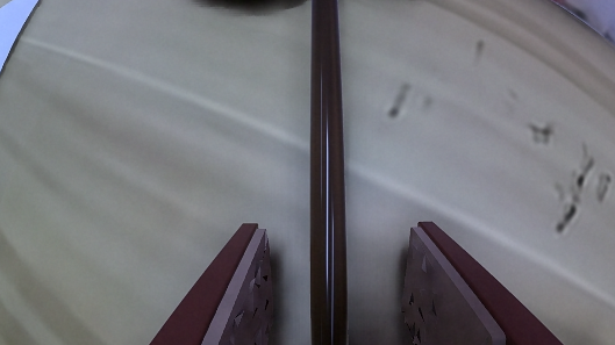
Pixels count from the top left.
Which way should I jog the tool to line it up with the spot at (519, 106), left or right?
right
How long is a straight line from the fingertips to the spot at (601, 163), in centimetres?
11.3cm
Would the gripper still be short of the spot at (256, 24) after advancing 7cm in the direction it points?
no
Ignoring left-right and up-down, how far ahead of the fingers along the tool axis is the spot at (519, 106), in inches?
1.5in
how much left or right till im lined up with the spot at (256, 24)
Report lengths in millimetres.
left by 28mm
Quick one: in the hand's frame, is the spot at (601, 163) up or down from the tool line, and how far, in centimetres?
up by 2.5cm
